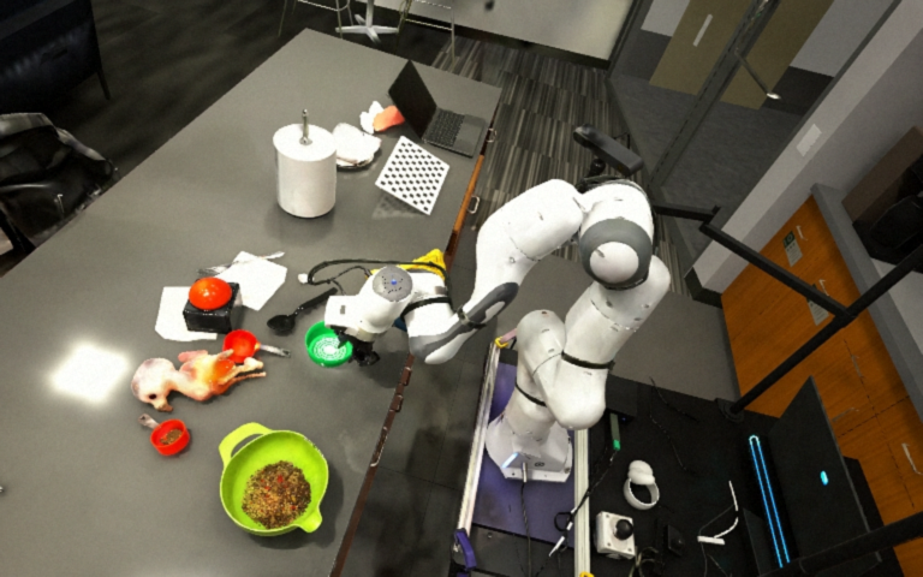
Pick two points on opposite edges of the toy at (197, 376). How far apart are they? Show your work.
Real span ~ 11.1 cm
Edges: (191, 352), (203, 401)
Apparent span = sqrt((203 - 191)**2 + (401 - 352)**2) = 50 px
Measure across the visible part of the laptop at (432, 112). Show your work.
Real span ~ 39.1 cm
Edges: (393, 81), (476, 147)
Apparent span = sqrt((476 - 393)**2 + (147 - 81)**2) = 106 px
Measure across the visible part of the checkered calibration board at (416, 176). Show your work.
Real span ~ 20.0 cm
Edges: (388, 160), (439, 189)
Apparent span = sqrt((439 - 388)**2 + (189 - 160)**2) = 59 px
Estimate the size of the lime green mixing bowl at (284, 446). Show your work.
Real span ~ 19.0 cm
Edges: (221, 479), (328, 479)
Apparent span = 328 - 221 = 107 px
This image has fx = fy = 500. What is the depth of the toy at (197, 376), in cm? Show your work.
Distance from the camera = focal length * real span / apparent span = 500 * 11.1 / 50 = 111.0 cm
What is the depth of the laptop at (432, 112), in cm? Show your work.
Distance from the camera = focal length * real span / apparent span = 500 * 39.1 / 106 = 184.4 cm
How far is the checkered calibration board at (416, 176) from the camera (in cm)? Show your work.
Distance from the camera = focal length * real span / apparent span = 500 * 20.0 / 59 = 169.5 cm
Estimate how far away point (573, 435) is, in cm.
130.1
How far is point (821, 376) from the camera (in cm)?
204.6
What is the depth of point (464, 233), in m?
3.028
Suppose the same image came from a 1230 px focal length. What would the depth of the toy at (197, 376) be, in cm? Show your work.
Distance from the camera = focal length * real span / apparent span = 1230 * 11.1 / 50 = 273.1 cm
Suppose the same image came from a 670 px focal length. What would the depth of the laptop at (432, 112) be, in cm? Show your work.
Distance from the camera = focal length * real span / apparent span = 670 * 39.1 / 106 = 247.1 cm
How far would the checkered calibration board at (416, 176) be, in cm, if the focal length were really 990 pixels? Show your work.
Distance from the camera = focal length * real span / apparent span = 990 * 20.0 / 59 = 335.6 cm
